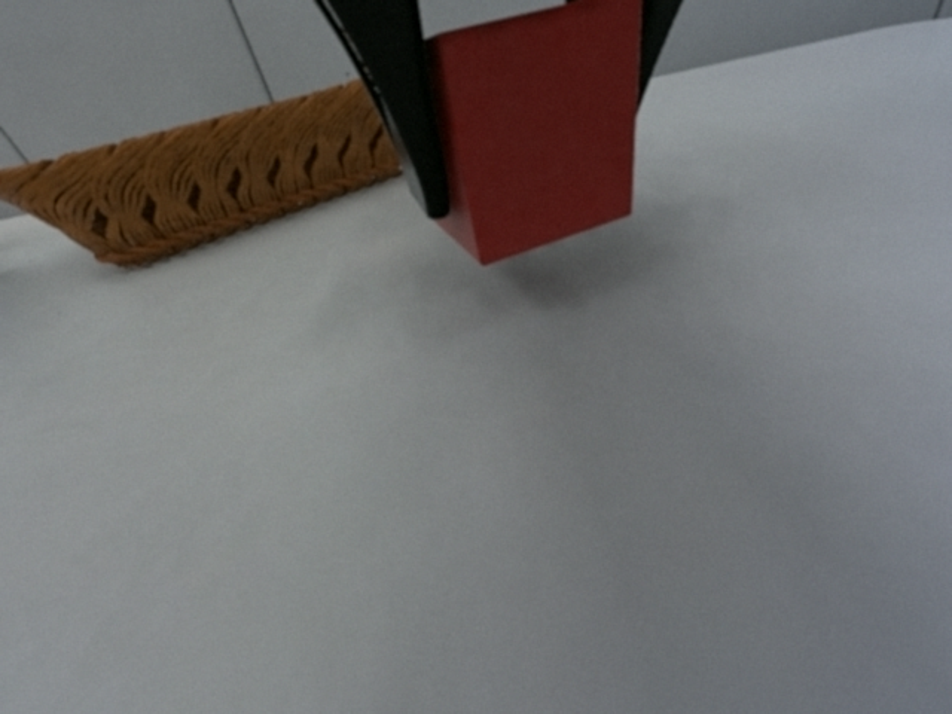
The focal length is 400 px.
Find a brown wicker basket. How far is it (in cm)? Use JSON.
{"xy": [301, 146], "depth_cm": 25.8}
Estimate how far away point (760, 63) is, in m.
0.425
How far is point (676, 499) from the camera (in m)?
0.069
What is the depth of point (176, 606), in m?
0.071
